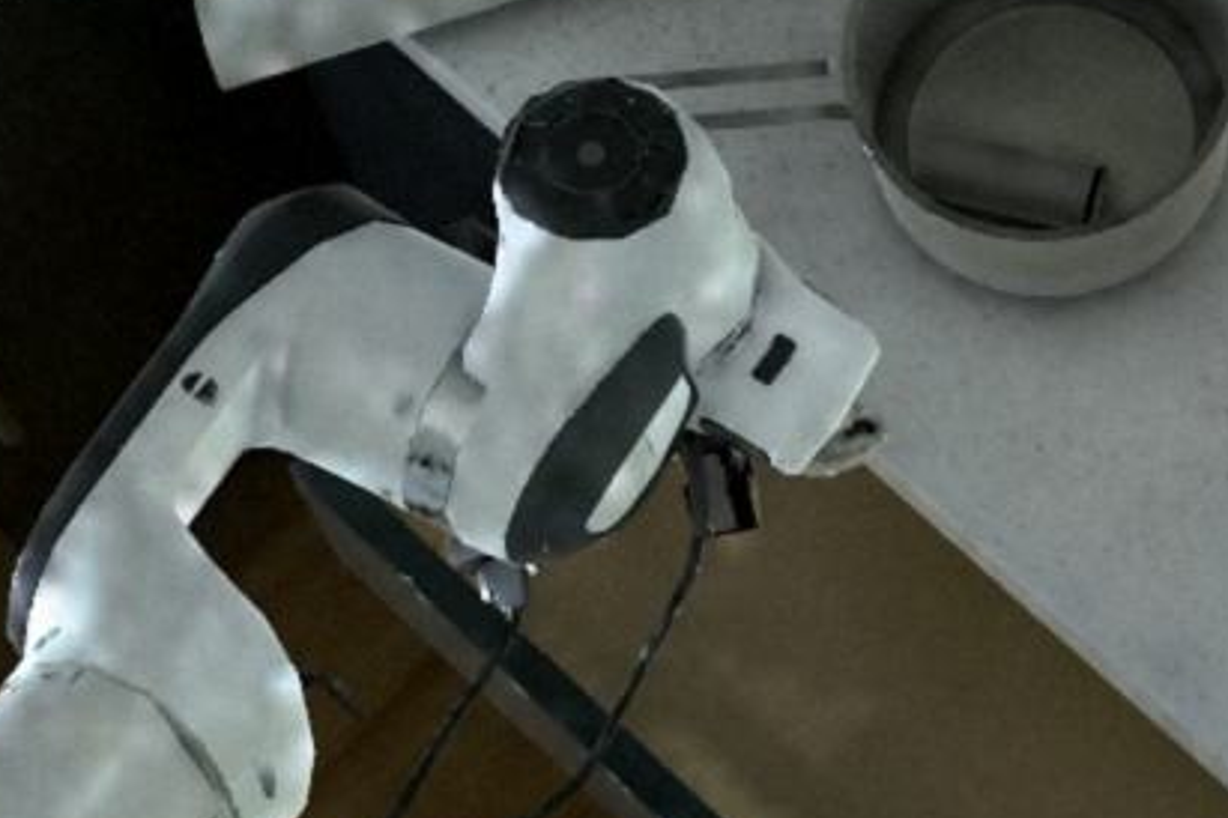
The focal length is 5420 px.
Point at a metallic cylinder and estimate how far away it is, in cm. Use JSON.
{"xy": [993, 174], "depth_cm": 239.3}
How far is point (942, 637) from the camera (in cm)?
253.9
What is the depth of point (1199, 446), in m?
2.373
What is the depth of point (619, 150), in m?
1.993
